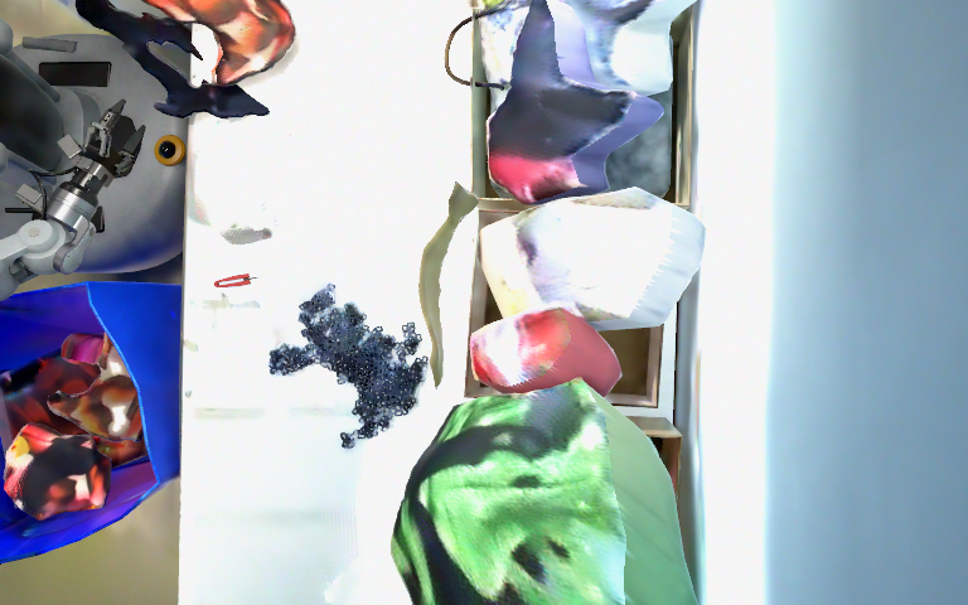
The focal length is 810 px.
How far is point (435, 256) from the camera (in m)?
1.247
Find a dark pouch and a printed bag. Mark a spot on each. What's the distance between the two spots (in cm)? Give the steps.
Dark pouch: at (546, 131), depth ≈ 122.8 cm
Printed bag: at (56, 488), depth ≈ 169.3 cm
Offset in the image plane ≈ 117.9 cm
Depth offset = 169.3 − 122.8 = 46.5 cm
Distance = √(offset in the image plane² + depth offset²) = √(117.9² + 46.5²) = 126.7 cm
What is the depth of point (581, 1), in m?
1.236
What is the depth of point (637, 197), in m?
1.153
